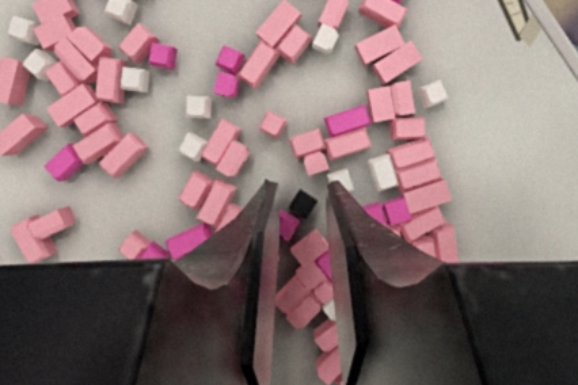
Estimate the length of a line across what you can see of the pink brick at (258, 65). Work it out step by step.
True span ≈ 1.6 cm
Opposite edges: (247, 82), (271, 46)
Span in the image = √((271 − 247)² + (82 − 46)²) = 43 px
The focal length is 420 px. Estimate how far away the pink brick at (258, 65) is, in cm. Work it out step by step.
Distance = focal length × true span ÷ span in the image = 420 × 1.6 ÷ 43 = 15.6 cm
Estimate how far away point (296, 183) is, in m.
0.17
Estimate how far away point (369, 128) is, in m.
0.17
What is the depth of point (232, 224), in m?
0.10
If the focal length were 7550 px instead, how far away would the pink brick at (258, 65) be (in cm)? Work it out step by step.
Distance = focal length × true span ÷ span in the image = 7550 × 1.6 ÷ 43 = 280.9 cm
